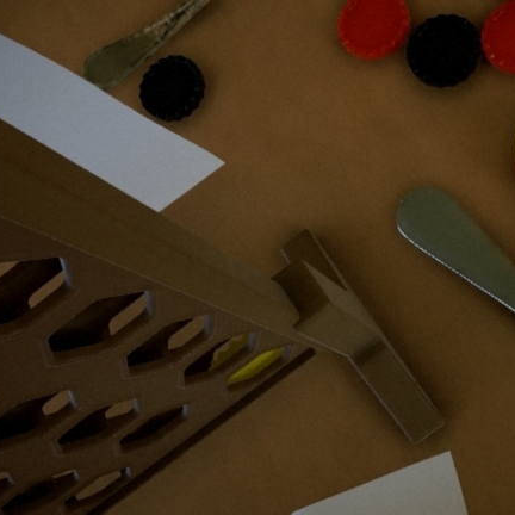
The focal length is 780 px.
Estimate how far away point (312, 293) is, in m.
0.239
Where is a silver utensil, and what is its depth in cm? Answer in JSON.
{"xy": [438, 222], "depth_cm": 31.8}
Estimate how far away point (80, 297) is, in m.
0.155
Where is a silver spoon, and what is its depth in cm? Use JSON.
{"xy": [113, 61], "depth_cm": 38.4}
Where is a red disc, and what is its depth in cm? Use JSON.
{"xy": [513, 23], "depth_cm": 32.7}
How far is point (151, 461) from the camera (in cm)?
27.6
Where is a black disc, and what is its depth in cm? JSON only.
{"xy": [184, 81], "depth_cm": 36.7}
